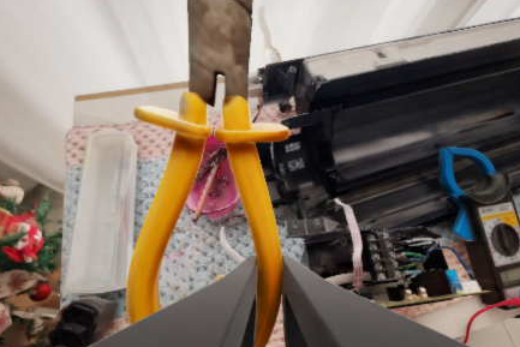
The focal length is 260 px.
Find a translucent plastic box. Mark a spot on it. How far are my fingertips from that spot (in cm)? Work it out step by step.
Where the fingertips would meet: at (269, 270), depth ≈ 9.9 cm
Translucent plastic box: at (99, 191), depth ≈ 32.7 cm
Ahead = object depth - fingertip depth = 32.7 - 9.9 = 22.8 cm
Right of the fingertips ≈ -21.2 cm
Down from the fingertips ≈ -1.9 cm
Total distance = sqrt(ahead^2 + right^2 + down^2) = sqrt(22.8^2 + (-21.2)^2 + (-1.9)^2) = 31.2 cm
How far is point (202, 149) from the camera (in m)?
0.07
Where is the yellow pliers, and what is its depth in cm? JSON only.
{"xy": [229, 17], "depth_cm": 6.9}
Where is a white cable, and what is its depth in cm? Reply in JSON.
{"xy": [225, 244], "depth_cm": 28.3}
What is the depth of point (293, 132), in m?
0.44
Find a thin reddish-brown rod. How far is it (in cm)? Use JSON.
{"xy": [197, 216], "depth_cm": 30.0}
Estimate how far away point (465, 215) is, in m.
0.36
